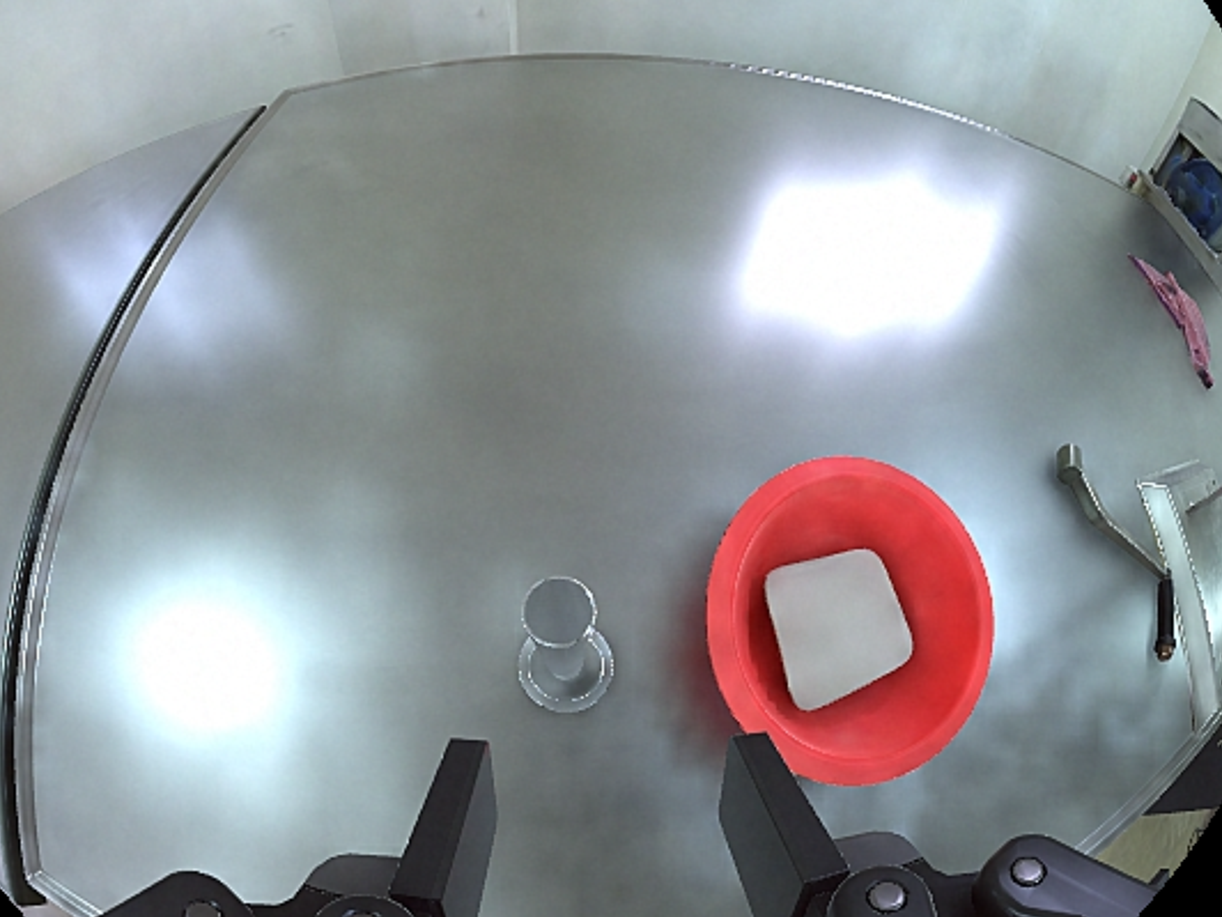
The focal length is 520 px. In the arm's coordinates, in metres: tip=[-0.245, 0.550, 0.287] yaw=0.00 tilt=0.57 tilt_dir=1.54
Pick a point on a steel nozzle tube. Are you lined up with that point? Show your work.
Steel nozzle tube: pixel (589, 672)
Spot straight below the gripper: (584, 731)
Error right in the image ≈ 0.002 m
Error up in the image ≈ 0.033 m
Image right, in the arm's axes = (cos(yaw), sin(yaw)) = (cos(0.00), sin(0.00)) = (1.000, 0.000)
Image up, in the arm's axes = (-sin(yaw), cos(yaw)) = (0.000, 1.000)
Move = error right * image right + error up * image up = 0.002 * (1.000, 0.000) + 0.033 * (0.000, 1.000) = (0.002, 0.033) m
New position = tip + move = (-0.245, 0.550) + (0.002, 0.033) = (-0.243, 0.583) m
Length of the move = sqrt(0.002^2 + 0.033^2) = 0.033 m
Lined up (within 0.02 m)? 0.033 >= 0.02, so no
